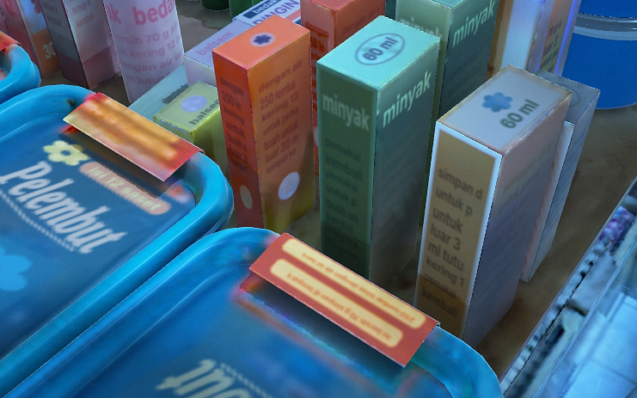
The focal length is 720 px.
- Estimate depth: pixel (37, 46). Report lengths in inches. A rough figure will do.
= 18
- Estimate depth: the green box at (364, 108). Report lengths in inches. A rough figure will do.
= 10
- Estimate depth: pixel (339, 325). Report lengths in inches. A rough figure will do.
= 9
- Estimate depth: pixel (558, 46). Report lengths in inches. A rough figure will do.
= 14
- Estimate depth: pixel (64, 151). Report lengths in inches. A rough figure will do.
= 13
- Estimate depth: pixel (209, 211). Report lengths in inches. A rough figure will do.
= 11
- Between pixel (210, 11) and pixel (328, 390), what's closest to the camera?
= pixel (328, 390)
